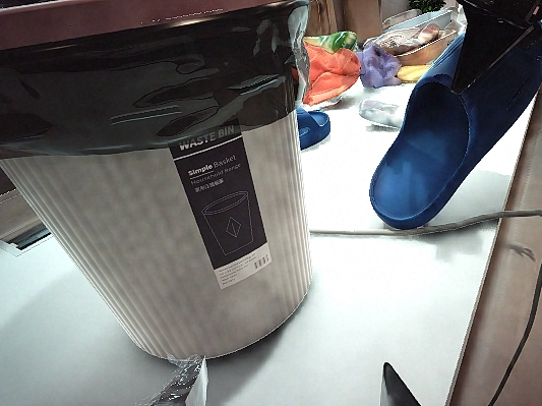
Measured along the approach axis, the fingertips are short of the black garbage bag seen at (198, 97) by 10.7 cm.
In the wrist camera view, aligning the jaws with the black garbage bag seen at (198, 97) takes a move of 5.2 cm to the left and 6.5 cm up.
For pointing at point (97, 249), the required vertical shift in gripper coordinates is down.
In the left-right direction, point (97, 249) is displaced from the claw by 13.5 cm to the left.
